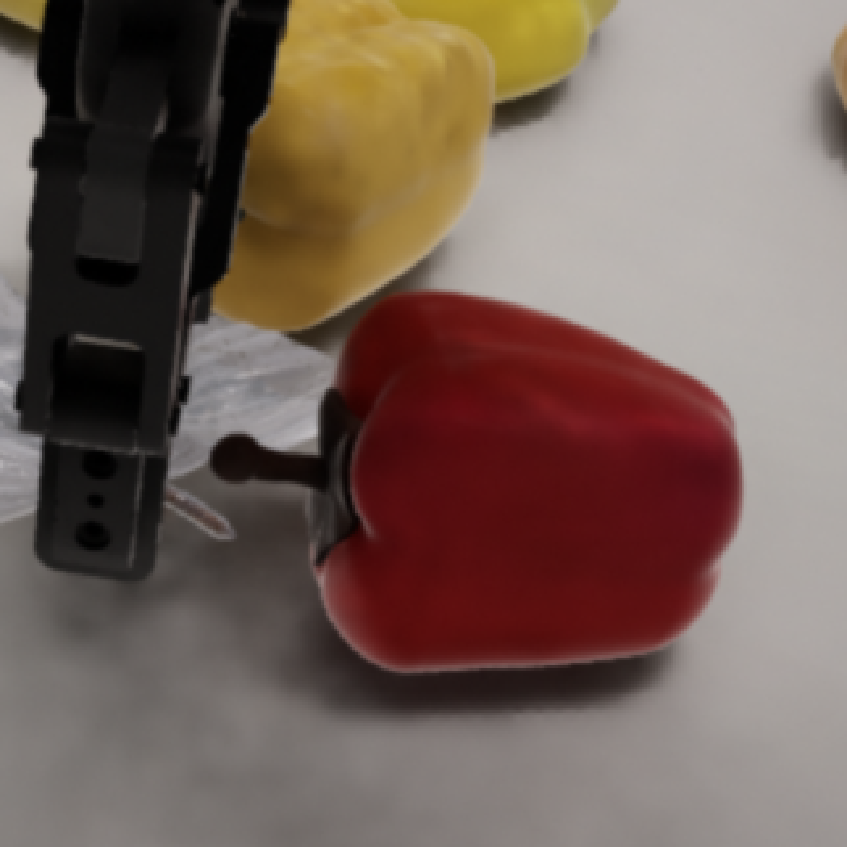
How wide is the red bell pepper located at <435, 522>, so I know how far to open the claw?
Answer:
About 3.0 in.
